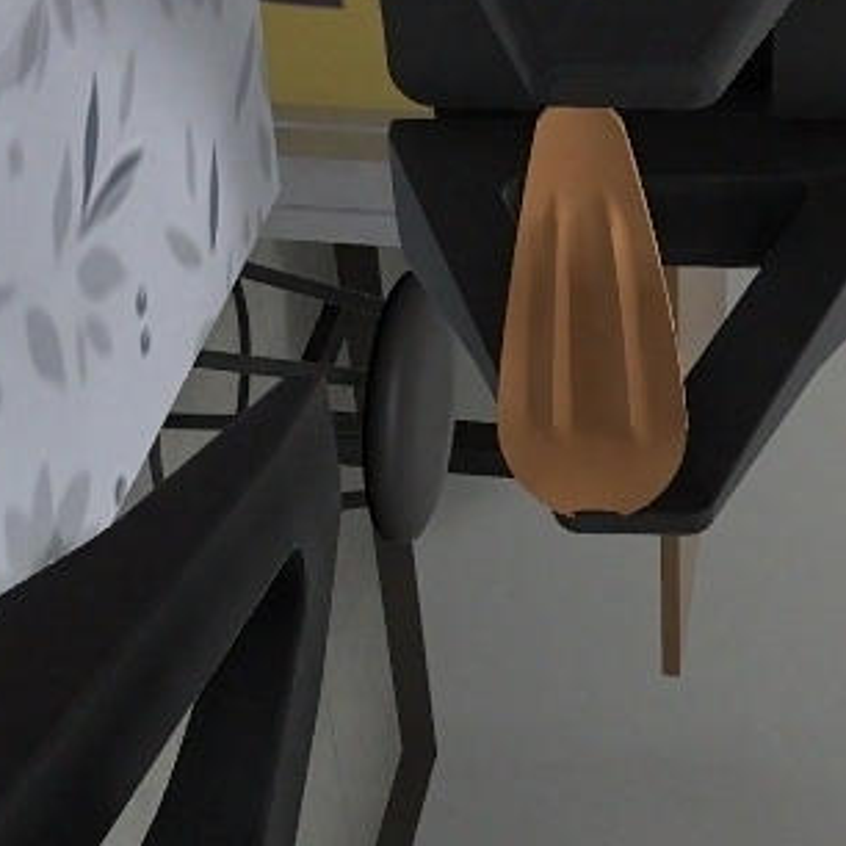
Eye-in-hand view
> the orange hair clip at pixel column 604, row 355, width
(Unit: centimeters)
Around 1.5 cm, I'd say.
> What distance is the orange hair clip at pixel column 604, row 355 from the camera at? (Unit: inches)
Maybe 6.9 in.
